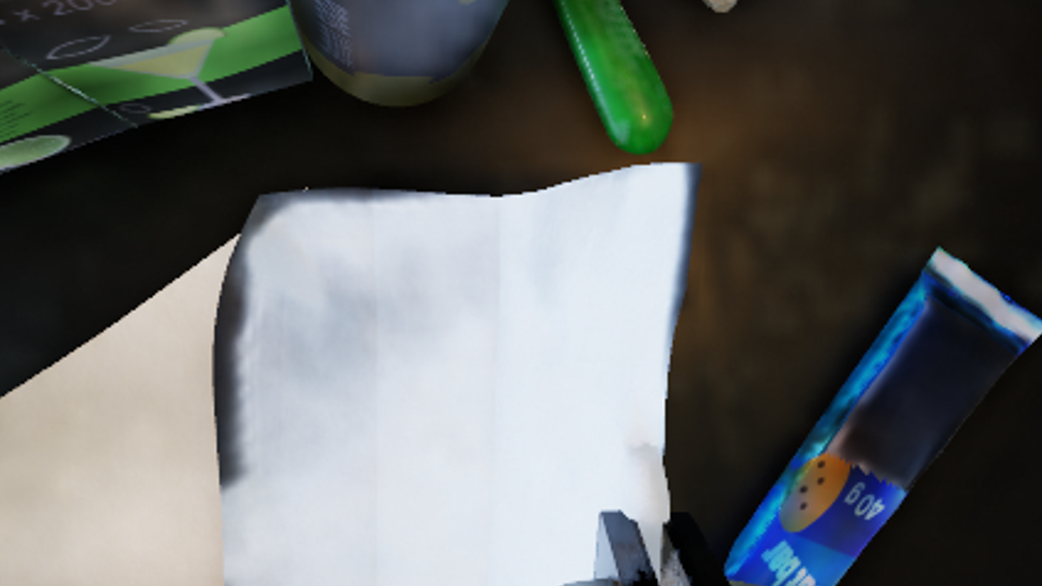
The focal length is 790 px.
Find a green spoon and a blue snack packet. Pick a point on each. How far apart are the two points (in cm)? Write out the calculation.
Green spoon: at (602, 28), depth ≈ 23.6 cm
Blue snack packet: at (917, 407), depth ≈ 26.7 cm
Offset across the image ≈ 15.9 cm
Depth offset = 26.7 - 23.6 = 3.1 cm
Distance = √(offset across the image² + depth offset²) = √(15.9² + 3.1²) = 16.2 cm
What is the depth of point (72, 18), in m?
0.142
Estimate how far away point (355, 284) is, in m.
0.233
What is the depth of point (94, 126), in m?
0.209
